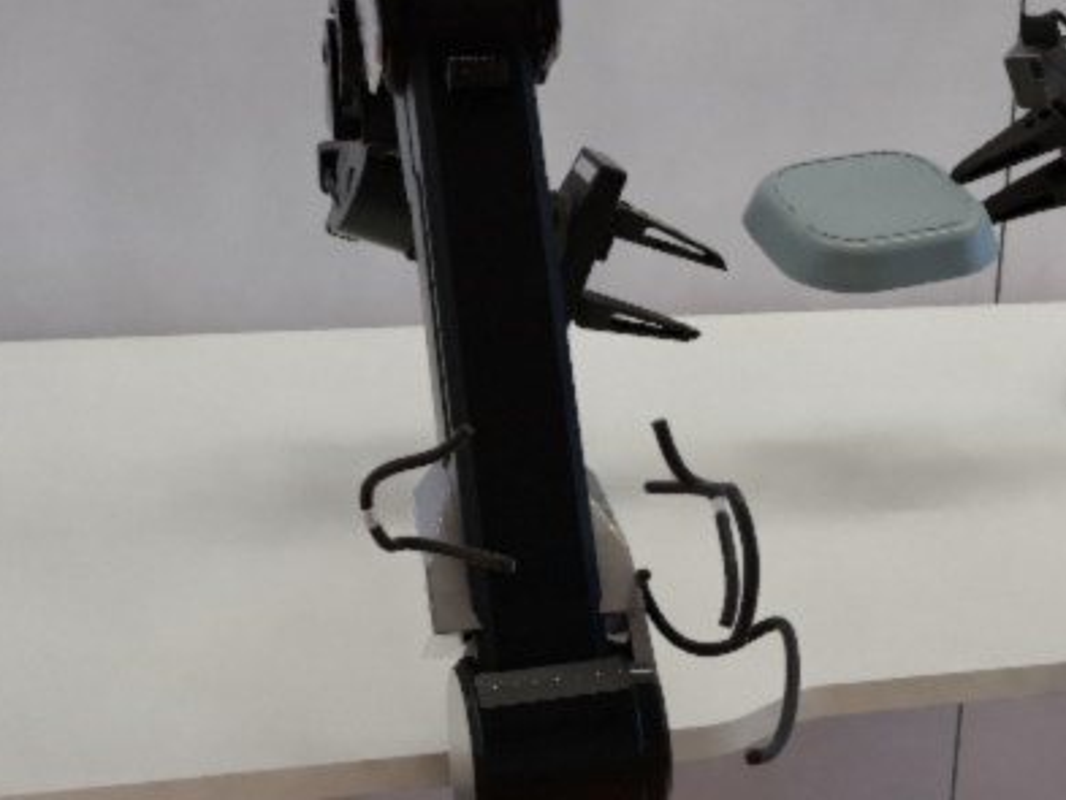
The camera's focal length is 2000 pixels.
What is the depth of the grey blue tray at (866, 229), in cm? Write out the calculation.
Actual size ≈ 12.7 cm
Edges: (754, 240), (978, 203)
Apparent size = √((978 - 754)² + (240 - 203)²) = 227 px
Depth = focal length × actual size / apparent size = 2000 × 12.7 / 227 = 111.9 cm
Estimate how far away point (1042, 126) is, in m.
1.135
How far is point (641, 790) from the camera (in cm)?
73.8
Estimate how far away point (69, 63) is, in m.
1.281
